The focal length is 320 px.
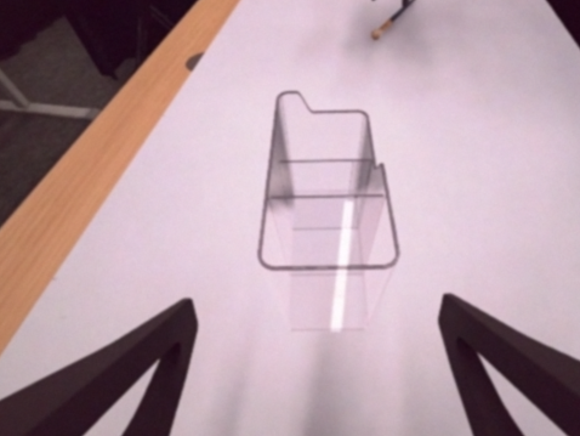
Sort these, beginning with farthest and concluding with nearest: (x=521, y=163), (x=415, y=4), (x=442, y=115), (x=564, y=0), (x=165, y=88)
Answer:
(x=564, y=0), (x=415, y=4), (x=165, y=88), (x=442, y=115), (x=521, y=163)

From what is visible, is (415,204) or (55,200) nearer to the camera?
(415,204)

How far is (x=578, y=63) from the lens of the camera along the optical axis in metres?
0.36

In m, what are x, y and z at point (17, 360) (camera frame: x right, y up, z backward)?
(-0.177, -0.093, -0.224)

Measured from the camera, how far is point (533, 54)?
15.00 inches

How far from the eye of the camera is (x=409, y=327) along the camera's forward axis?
0.679ft

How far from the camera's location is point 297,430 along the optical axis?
18.2cm

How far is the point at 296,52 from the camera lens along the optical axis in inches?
16.75

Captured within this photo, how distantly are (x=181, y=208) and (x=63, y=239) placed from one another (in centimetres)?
11.4

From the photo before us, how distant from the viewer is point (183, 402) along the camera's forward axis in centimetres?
19.8

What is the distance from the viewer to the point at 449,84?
358 mm

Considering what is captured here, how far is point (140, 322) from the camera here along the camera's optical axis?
230 millimetres

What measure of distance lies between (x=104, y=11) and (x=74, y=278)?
1811 mm

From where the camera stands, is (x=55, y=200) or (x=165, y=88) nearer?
(x=55, y=200)

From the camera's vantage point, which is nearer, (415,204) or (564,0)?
(415,204)

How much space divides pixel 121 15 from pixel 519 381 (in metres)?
2.02

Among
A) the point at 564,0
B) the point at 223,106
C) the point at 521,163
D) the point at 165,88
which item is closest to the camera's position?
the point at 521,163

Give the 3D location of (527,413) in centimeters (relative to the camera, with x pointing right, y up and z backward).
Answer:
(13.7, -11.3, -17.2)

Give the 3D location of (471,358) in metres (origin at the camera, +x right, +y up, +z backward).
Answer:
(0.057, -0.044, -0.095)

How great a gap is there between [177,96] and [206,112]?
0.05 metres

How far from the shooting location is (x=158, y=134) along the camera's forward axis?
0.35 metres

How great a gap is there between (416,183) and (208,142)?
21.2 cm

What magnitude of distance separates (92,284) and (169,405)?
0.618 feet
